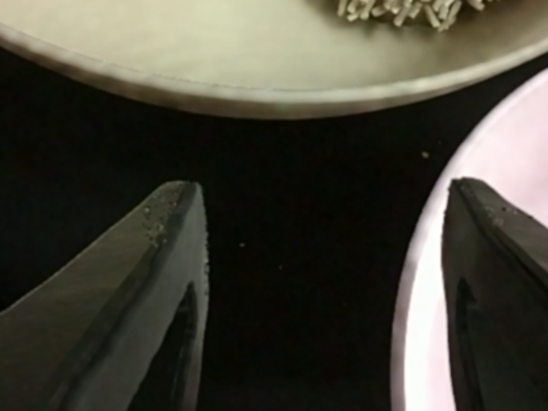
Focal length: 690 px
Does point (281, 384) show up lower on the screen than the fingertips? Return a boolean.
True
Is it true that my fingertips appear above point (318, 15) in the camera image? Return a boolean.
False
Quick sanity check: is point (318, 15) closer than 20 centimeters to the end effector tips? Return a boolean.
True
